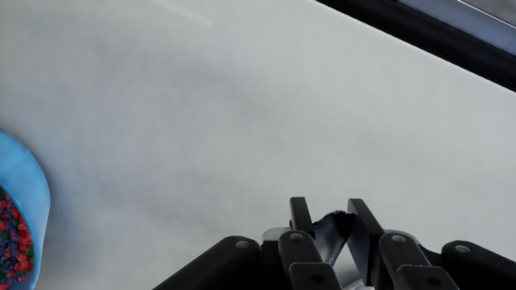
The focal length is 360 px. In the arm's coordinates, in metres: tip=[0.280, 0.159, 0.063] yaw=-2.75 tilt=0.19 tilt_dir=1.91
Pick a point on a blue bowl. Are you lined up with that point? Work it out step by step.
Blue bowl: at (31, 207)
Where the gripper would land: (302, 130)
Offset right in the picture ≈ -0.178 m
Offset up in the picture ≈ -0.037 m
Picture right, in the arm's axes = (cos(yaw), sin(yaw)) = (cos(-2.75), sin(-2.75)) = (-0.924, -0.382)
Picture up, in the arm's axes = (-sin(yaw), cos(yaw)) = (0.382, -0.924)
Move = offset right · picture right + offset up · picture up = -0.178 · (-0.924, -0.382) + (-0.037) · (0.382, -0.924) = (0.150, 0.102) m
Target = tip + move = (0.280, 0.159) + (0.150, 0.102) = (0.430, 0.261) m
Length of the move = √(0.150² + 0.102²) = 0.181 m
Lined up (within 0.02 m)? 0.181 ≥ 0.02, so no
